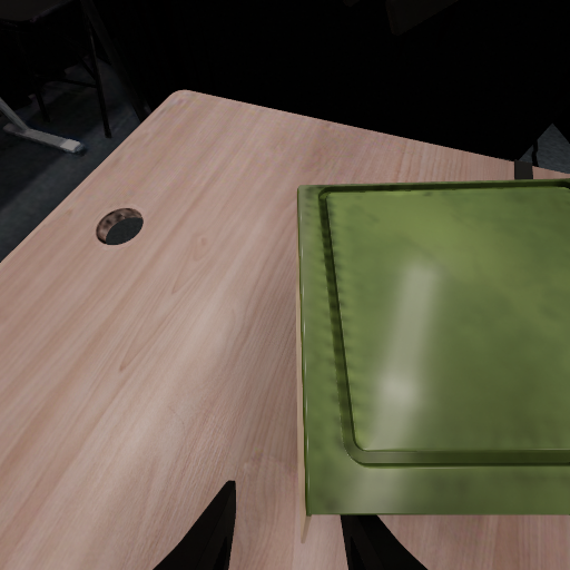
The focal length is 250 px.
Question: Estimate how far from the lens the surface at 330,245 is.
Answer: 0.11 m

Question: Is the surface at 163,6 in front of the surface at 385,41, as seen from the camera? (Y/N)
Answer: N

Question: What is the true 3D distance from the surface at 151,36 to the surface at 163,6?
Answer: 0.18 m

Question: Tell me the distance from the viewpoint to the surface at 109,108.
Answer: 1.41 m

